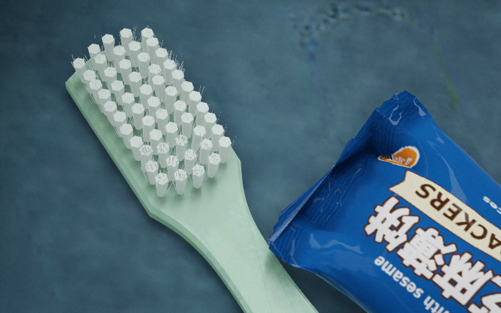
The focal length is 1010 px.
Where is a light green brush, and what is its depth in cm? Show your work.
Pixel: (124, 98)
Edge pixels: (148, 214), (237, 157)
Size in the image = sqrt((237 - 148)^2 + (214 - 157)^2) = 106 px
Actual size: about 3.3 cm
Depth = focal length * actual size / size in the image = 1010 * 3.3 / 106 = 31.4 cm
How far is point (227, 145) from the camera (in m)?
0.302
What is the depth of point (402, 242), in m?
0.274
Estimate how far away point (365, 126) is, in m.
0.301
